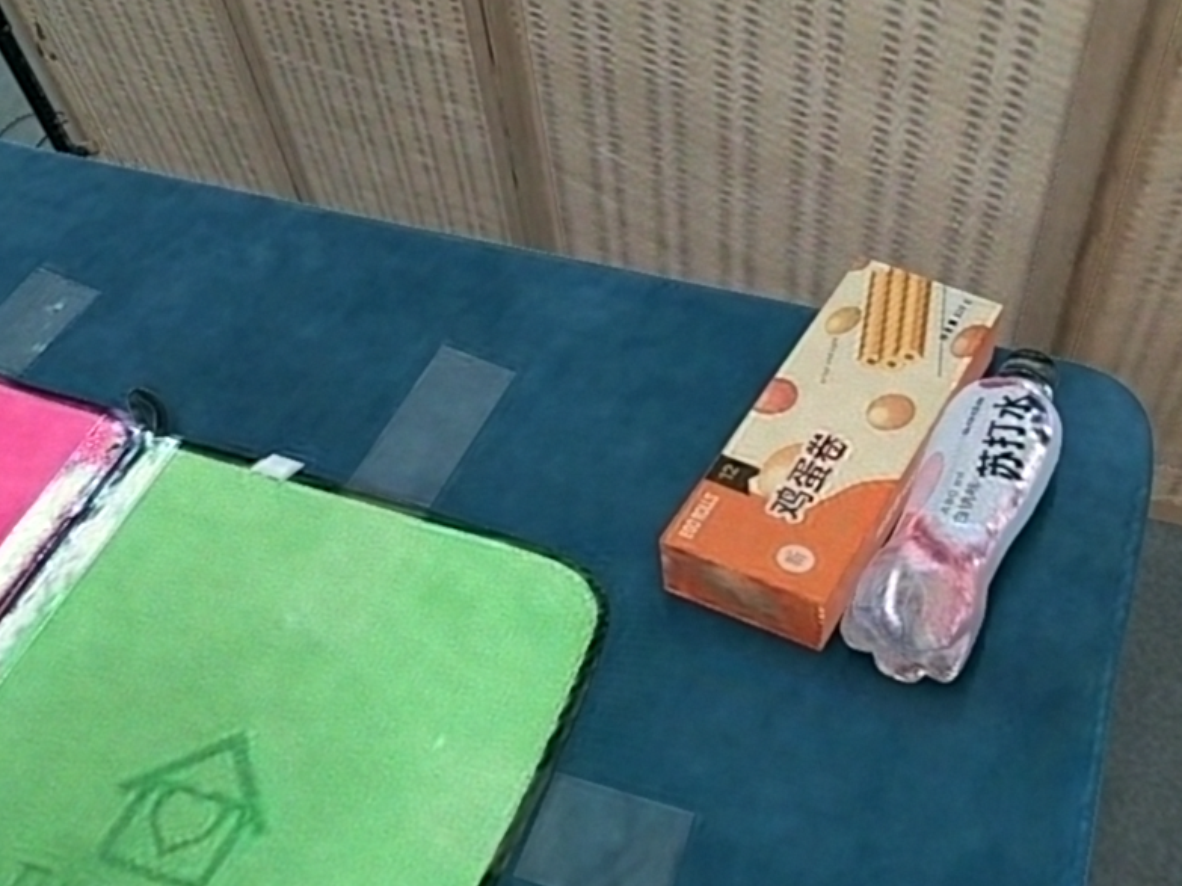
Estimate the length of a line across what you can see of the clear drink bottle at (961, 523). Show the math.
Actual size ~ 5.3 cm
Opposite edges: (907, 499), (1008, 545)
Apparent size = sqrt((1008 - 907)**2 + (545 - 499)**2) = 111 px
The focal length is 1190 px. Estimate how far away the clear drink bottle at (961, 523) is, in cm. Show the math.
Depth = focal length * actual size / apparent size = 1190 * 5.3 / 111 = 56.8 cm
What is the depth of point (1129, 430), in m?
0.661
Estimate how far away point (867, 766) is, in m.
0.548
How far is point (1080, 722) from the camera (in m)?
0.558
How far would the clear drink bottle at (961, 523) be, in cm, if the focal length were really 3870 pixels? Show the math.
Depth = focal length * actual size / apparent size = 3870 * 5.3 / 111 = 184.8 cm
